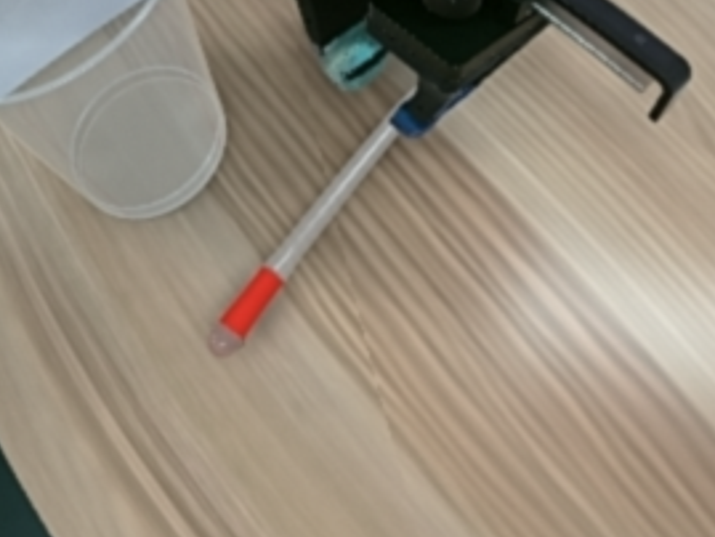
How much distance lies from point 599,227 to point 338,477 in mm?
122

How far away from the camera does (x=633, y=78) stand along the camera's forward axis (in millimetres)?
135

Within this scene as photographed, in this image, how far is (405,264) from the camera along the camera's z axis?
0.739ft

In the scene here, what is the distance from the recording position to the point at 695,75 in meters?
0.24

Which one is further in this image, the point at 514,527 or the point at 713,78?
the point at 713,78

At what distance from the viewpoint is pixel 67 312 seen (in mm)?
230

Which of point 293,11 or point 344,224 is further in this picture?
point 293,11

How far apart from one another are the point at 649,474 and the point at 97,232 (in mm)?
210

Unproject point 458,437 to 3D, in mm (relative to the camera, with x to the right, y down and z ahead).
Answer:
(31, 53, 206)

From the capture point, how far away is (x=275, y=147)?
0.24 m

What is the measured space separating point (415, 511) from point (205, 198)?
12.9 centimetres

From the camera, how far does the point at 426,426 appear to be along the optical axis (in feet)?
0.68

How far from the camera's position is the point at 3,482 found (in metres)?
0.43

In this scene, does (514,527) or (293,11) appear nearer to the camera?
(514,527)

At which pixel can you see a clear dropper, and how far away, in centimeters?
[229, 336], 21.1 centimeters

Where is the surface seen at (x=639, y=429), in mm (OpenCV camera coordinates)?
(90, 53, 201)

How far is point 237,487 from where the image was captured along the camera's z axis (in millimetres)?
206

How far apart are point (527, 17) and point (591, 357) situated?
11.4 centimetres
